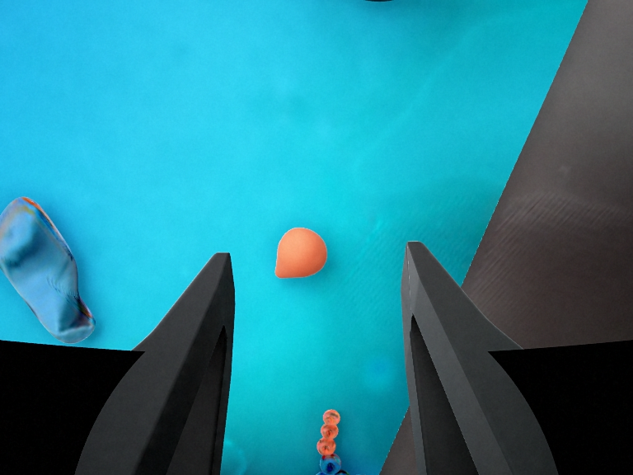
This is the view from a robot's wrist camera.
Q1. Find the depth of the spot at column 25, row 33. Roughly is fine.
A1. 17 centimetres

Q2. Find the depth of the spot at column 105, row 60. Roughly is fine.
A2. 17 centimetres

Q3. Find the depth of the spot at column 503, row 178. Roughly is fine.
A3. 17 centimetres

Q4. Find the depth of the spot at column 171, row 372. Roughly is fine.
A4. 9 centimetres

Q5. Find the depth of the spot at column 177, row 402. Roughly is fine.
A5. 9 centimetres

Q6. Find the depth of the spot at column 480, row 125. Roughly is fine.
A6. 17 centimetres

